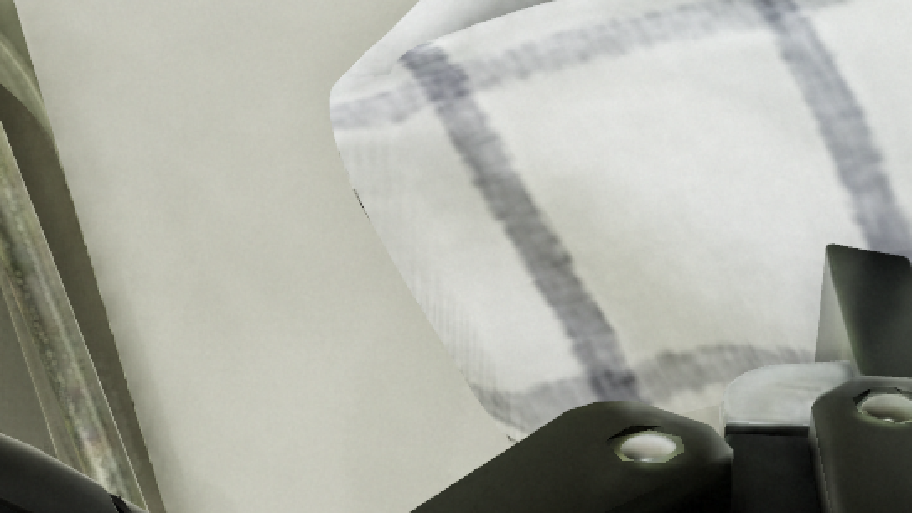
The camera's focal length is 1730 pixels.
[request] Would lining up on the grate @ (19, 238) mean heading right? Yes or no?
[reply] no
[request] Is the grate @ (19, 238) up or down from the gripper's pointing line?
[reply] down
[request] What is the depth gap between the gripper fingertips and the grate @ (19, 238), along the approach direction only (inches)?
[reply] approximately 2.6 inches
